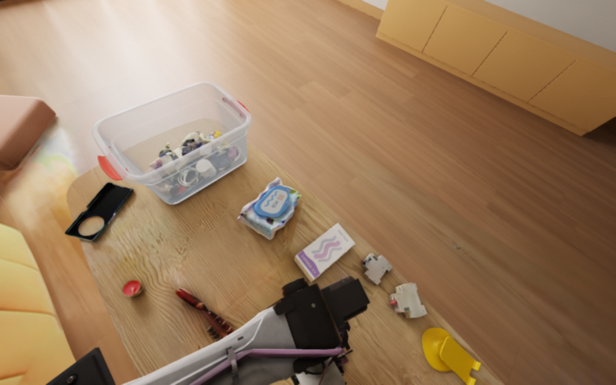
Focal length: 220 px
The distance between the lens and pixel (257, 116) is 1.474 metres.
Checking the white box at (334, 237) against the reddish-brown brush at (224, 328), the farther from the camera turns out to be the white box.
Looking through the camera, the wet wipes pack at (280, 206) is about 0.617 metres away.
The wide white circuit breaker at (402, 299) has a depth from the camera of 0.558 metres.
Seen from the camera, the black phone case at (109, 209) lies at a depth of 0.611 metres.
From the camera's viewpoint, the closer of the clear storage bin at (156, 121) and the yellow phone stand at (449, 356) is the yellow phone stand.
Between pixel (579, 272) and pixel (235, 279), the more distant from the lens is pixel (579, 272).
